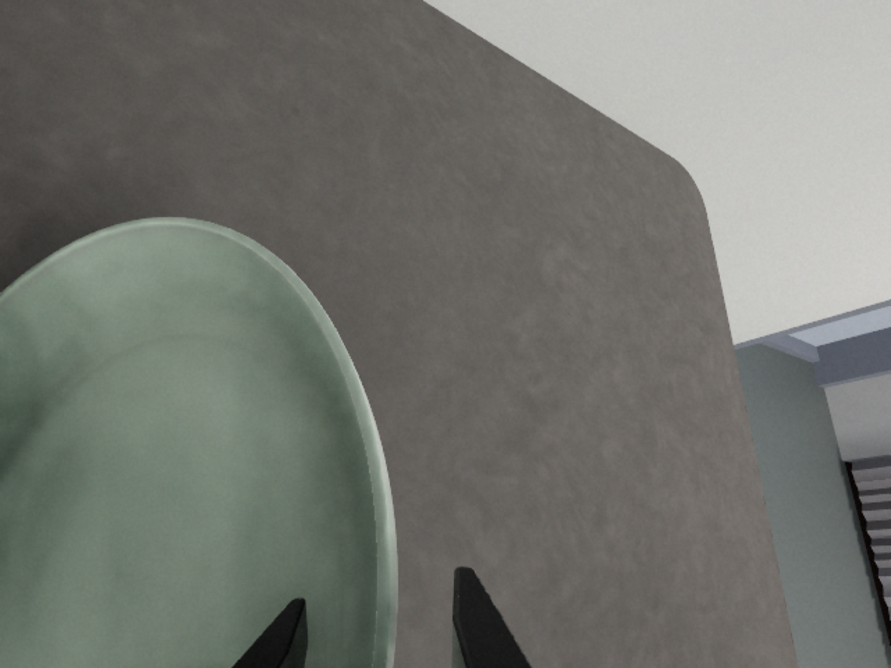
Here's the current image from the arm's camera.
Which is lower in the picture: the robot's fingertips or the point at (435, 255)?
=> The robot's fingertips are lower in the picture.
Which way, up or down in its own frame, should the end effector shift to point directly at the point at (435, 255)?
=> Move the gripper down.
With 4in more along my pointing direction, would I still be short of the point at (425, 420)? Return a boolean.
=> true
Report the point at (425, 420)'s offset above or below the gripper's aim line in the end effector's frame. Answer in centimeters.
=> Shift 9.5cm down.
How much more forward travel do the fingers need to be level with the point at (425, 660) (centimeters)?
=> Something like 14.7cm.
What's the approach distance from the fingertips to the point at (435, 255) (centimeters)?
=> 31.1cm.
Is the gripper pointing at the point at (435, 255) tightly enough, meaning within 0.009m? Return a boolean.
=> false
